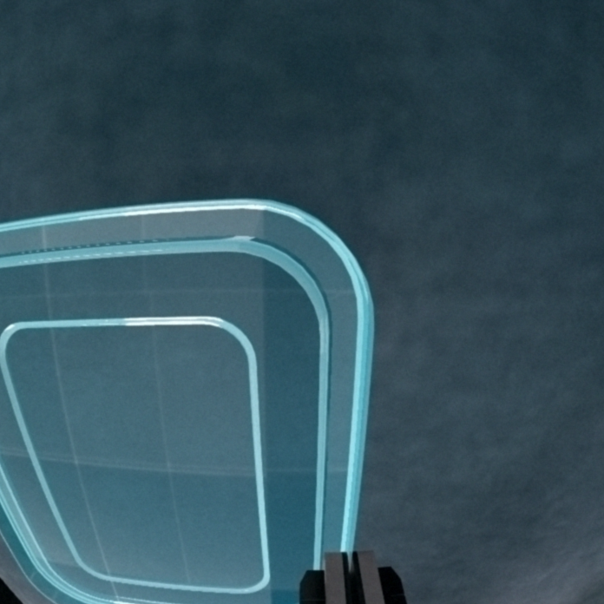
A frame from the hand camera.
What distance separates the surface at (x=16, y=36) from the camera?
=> 9.6 centimeters
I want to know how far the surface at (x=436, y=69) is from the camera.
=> 10.8 centimeters
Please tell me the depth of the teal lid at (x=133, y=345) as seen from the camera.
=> 9.3 centimeters
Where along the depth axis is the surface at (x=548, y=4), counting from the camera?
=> 9.8 centimeters
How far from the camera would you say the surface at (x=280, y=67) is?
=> 10.8 centimeters
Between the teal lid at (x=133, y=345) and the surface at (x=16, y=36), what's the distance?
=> 10.7 centimeters
